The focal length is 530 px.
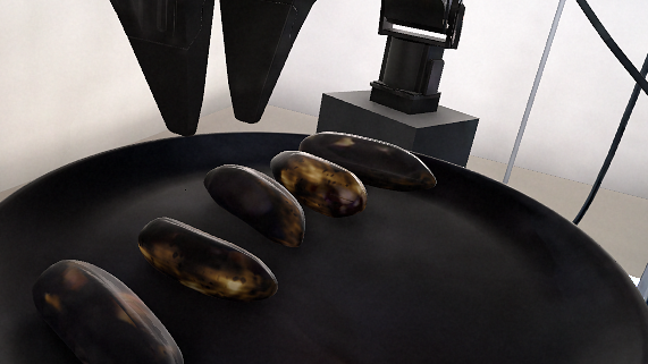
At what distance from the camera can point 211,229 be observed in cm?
28.0

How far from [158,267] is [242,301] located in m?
0.041

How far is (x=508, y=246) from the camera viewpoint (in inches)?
11.75

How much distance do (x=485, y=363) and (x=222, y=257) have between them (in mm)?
112

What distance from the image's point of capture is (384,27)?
2.020 ft

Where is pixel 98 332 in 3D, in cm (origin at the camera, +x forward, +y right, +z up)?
(16.9, -7.2, -4.8)

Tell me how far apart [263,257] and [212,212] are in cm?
5.4

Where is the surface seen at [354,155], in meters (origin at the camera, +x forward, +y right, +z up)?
(0.351, 0.020, 0.017)

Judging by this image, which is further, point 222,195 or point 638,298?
point 222,195

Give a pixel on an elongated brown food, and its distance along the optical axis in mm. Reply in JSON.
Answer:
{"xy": [238, 187], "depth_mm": 284}

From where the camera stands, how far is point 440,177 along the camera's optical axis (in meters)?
0.364

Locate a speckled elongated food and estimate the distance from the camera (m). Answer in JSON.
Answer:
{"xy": [329, 191], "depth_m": 0.295}

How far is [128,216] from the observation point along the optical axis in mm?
284

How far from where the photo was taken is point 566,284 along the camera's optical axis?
262 millimetres

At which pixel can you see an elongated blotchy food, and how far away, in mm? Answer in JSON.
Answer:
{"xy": [115, 327], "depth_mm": 170}

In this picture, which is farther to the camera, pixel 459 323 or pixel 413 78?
pixel 413 78

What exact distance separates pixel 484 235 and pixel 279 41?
0.553 ft

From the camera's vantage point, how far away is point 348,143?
14.00 inches

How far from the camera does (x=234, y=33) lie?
0.740 feet

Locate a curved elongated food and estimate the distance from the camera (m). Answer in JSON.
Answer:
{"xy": [219, 267], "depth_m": 0.217}

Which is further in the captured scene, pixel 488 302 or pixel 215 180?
pixel 215 180
